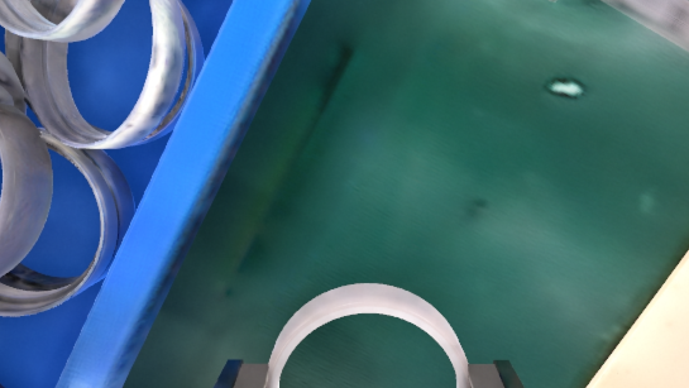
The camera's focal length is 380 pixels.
How much distance separates the camera from the grey ring near (18,12)? approximately 115 mm
Depth of the plastic ring near (436,324) from the viewer? approximately 102 mm
depth of the spot at (201,10) approximately 132 mm
How far away does the spot at (458,316) sit from the point where this was shot? approximately 146 mm
Ranking the spot at (445,250) and the spot at (154,315) by distance from the camera, which comes out farther? the spot at (445,250)
